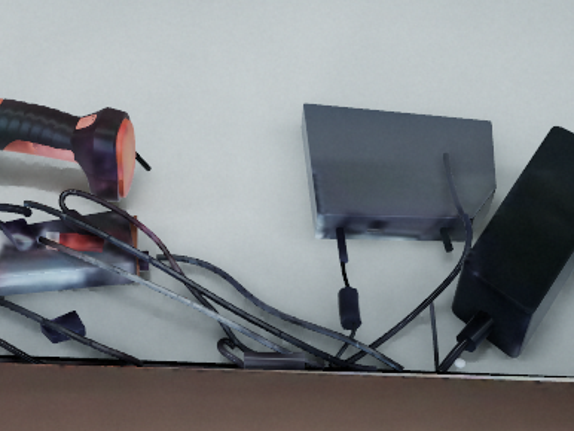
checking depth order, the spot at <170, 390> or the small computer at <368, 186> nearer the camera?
spot at <170, 390>
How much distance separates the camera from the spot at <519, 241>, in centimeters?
77.0
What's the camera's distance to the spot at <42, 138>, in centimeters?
80.7
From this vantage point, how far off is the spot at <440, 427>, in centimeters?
69.5
